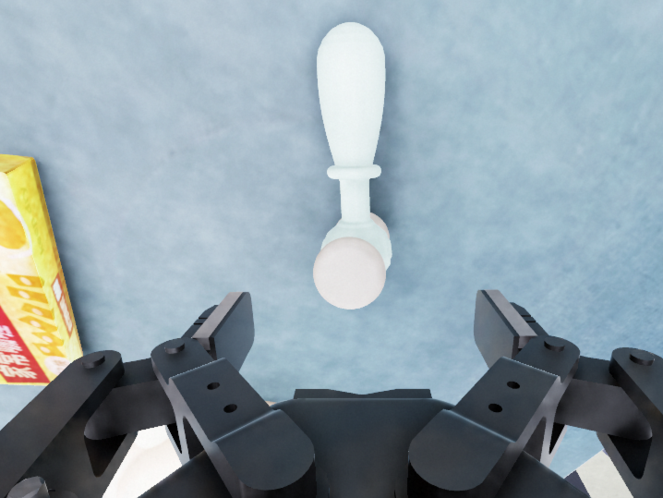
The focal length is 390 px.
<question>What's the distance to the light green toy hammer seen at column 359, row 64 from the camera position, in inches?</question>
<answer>About 6.6 inches.</answer>
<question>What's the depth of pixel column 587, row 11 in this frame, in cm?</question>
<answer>About 18.3 centimeters.</answer>
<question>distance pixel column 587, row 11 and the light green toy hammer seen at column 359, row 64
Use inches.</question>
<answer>About 4.6 inches.</answer>
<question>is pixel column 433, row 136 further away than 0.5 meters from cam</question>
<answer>No.</answer>
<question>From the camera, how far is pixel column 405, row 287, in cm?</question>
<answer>About 26.4 centimeters.</answer>
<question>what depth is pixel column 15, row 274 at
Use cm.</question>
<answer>About 22.8 centimeters.</answer>
